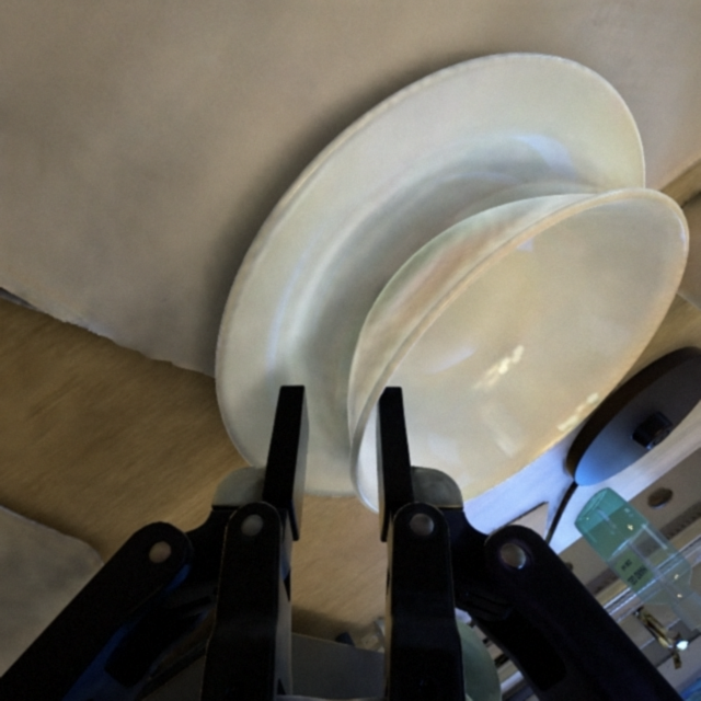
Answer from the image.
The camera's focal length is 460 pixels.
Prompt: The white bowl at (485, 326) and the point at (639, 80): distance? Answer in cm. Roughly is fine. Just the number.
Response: 10

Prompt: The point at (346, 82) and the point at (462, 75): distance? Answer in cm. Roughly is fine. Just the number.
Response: 3

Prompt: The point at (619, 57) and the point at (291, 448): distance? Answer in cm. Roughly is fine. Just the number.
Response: 16

